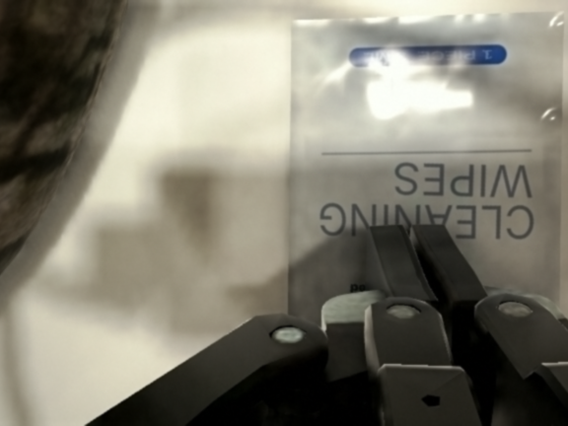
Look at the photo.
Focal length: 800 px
which farther the spot at pixel (400, 244) or the spot at pixel (381, 313) = The spot at pixel (400, 244).
the spot at pixel (74, 187) depth estimate = 184 mm.
the spot at pixel (288, 300) vs the spot at pixel (9, 188) nearer = The spot at pixel (9, 188).
the spot at pixel (399, 64) observed depth = 169 mm.
the spot at pixel (333, 150) observed depth = 173 mm.
distance from the spot at pixel (9, 188) to the spot at pixel (399, 64) = 83 mm.
distance from the spot at pixel (288, 300) to the spot at pixel (74, 187) = 56 mm.
point-to-point distance the spot at pixel (400, 244)–the spot at pixel (333, 150) = 29 mm.
